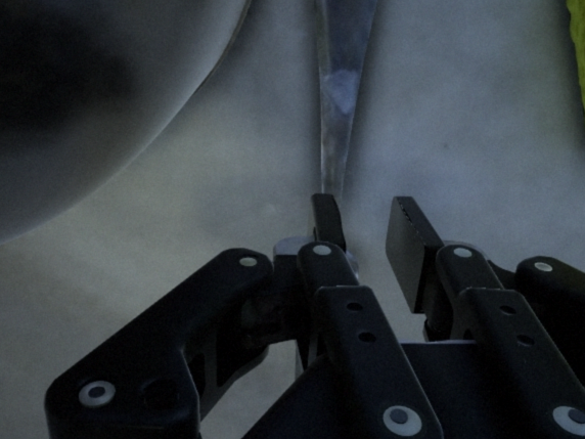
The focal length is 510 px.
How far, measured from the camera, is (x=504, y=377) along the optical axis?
3.30 inches

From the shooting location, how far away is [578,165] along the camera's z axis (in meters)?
0.183

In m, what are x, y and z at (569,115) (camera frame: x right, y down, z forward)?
(0.094, -0.036, 0.173)

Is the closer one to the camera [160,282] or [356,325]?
[356,325]

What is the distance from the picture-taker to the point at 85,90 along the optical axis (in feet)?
0.305

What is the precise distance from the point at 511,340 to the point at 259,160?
0.133m

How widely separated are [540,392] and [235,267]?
0.064 metres

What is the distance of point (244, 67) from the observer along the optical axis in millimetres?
183

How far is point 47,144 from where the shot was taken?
95 mm

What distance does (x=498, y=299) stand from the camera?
102 millimetres

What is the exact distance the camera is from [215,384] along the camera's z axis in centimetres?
10.9

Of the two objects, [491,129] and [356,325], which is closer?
[356,325]

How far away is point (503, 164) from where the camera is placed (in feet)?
0.615

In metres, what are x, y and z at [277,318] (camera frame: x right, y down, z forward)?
(-0.004, 0.023, 0.121)

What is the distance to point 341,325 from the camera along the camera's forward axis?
91 mm

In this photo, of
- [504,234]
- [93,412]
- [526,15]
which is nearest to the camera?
[93,412]

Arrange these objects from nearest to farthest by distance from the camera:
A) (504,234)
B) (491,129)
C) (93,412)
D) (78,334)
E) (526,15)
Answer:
(93,412) → (526,15) → (491,129) → (504,234) → (78,334)

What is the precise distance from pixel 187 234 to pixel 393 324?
0.344 ft

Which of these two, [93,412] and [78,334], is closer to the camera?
[93,412]

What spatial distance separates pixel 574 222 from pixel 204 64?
15.0 centimetres

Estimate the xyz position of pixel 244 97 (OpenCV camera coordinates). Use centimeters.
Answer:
(-1.8, -4.5, 19.0)

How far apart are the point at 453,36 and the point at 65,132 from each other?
0.125 m

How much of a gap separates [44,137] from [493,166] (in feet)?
0.502
